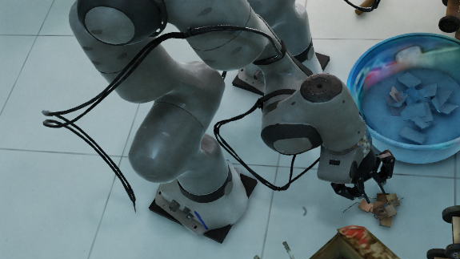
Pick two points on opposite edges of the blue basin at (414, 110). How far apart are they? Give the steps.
Actual span ≈ 31.6 cm
Opposite edges: (400, 34), (453, 154)
Span in pixels = √((453 − 400)² + (154 − 34)²) = 131 px
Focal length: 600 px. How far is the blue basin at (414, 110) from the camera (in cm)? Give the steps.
Distance = focal length × actual span / span in pixels = 600 × 31.6 / 131 = 144.7 cm
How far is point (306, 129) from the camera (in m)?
1.031
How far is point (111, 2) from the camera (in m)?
0.774
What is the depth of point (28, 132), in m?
1.623
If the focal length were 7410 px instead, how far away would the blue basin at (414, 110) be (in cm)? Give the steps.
Distance = focal length × actual span / span in pixels = 7410 × 31.6 / 131 = 1787.5 cm
